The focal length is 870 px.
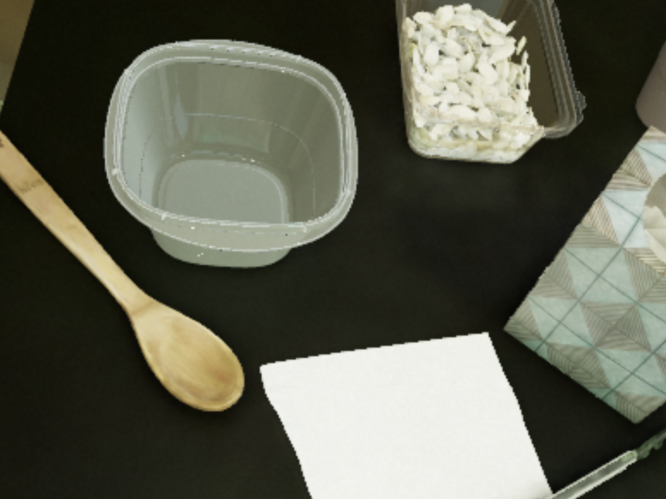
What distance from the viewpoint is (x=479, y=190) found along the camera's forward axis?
695 millimetres

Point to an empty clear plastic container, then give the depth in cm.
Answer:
[202, 143], 65.2 cm

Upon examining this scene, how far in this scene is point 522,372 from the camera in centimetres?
60.8

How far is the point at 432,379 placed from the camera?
1.932 feet

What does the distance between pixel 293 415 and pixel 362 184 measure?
0.20 meters

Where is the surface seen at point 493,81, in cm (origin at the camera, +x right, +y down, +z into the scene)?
(13.4, -14.1, 73.4)

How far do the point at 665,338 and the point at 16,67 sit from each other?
1.660 feet

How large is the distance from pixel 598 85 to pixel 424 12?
17.5 centimetres

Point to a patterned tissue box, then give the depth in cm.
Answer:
(585, 327), 56.7 cm

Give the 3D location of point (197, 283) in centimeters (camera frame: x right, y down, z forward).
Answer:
(-9.3, 2.3, 59.7)

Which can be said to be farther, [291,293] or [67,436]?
[291,293]

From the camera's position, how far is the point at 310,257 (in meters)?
0.63

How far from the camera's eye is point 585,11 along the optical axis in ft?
2.80

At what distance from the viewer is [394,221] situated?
0.66 meters

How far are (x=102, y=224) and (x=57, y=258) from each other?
0.04 metres

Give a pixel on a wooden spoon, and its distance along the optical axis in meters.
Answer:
(188,343), 0.562 meters

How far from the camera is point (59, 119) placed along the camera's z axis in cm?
65.2

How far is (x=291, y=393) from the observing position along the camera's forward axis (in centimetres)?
56.3

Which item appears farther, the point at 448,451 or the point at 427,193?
the point at 427,193

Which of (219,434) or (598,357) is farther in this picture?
(598,357)
